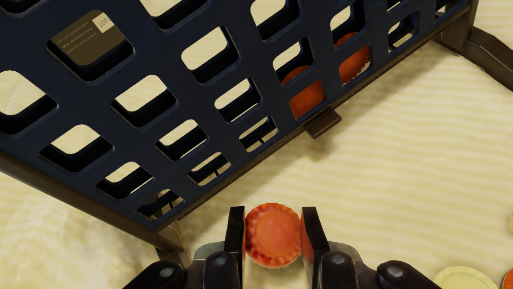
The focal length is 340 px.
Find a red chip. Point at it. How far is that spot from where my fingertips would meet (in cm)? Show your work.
Where the fingertips would meet: pixel (272, 225), depth ≈ 16.8 cm
Red chip: pixel (283, 240), depth ≈ 16.8 cm
Forward = object depth − fingertip depth = 16.8 − 16.8 = 0.0 cm
Right of the fingertips ≈ 0.5 cm
Down from the fingertips ≈ 0.7 cm
Total distance = √(forward² + right² + down²) = √(0.0² + 0.5² + 0.7²) = 0.9 cm
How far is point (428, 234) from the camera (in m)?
0.195
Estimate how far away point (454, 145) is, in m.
0.214
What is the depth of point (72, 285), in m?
0.206
